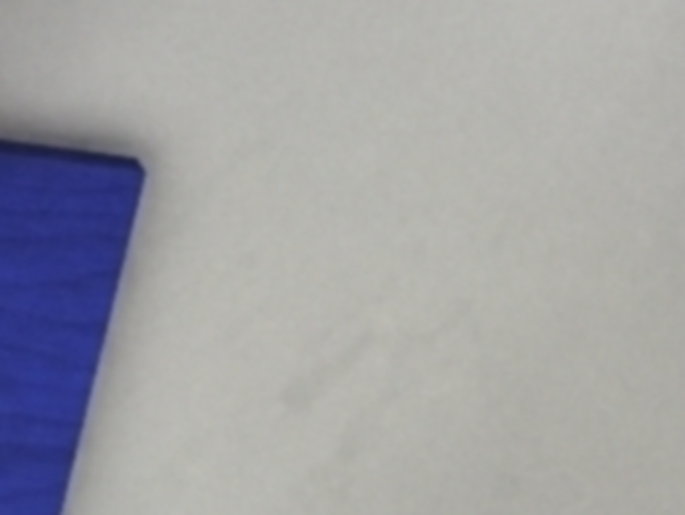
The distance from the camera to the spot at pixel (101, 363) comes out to 277 millimetres.
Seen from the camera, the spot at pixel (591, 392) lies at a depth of 314 millimetres.
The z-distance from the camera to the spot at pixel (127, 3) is 254 millimetres.
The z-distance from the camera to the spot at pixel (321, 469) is 301 millimetres.
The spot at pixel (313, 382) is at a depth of 292 millimetres.
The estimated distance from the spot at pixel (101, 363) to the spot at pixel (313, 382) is 35 millimetres.
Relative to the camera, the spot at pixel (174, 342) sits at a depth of 280 millimetres.
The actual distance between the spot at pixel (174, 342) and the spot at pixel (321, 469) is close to 37 millimetres.
